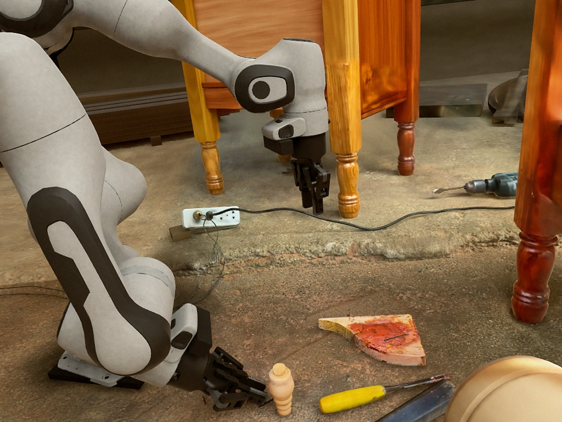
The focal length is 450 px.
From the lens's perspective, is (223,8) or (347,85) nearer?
(347,85)

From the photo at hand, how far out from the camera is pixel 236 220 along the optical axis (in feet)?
4.42

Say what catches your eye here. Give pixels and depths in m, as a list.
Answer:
- wooden board (397,349): 0.835 m
- small turned wooden post (284,386): 0.714 m
- black power cord (489,208): 1.278 m
- electric drill (501,181): 1.339 m

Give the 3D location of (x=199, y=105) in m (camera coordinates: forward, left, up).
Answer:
(1.546, 0.282, 0.366)

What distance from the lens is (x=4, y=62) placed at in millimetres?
455

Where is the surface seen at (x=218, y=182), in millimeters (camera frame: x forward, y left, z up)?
(1666, 234, 105)

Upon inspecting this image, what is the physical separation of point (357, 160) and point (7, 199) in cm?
149.0

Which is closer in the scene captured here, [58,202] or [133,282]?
[58,202]

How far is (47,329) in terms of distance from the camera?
1051mm

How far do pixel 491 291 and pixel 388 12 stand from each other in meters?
0.86

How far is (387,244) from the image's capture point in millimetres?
1196

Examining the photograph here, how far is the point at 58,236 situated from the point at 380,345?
1.992ft

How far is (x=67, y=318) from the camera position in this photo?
617 millimetres

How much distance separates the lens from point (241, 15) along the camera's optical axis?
53.15 inches

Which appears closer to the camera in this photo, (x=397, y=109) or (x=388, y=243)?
(x=388, y=243)

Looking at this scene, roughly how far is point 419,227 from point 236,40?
794 mm

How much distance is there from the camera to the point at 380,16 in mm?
1316

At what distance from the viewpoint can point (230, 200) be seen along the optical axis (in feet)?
5.23
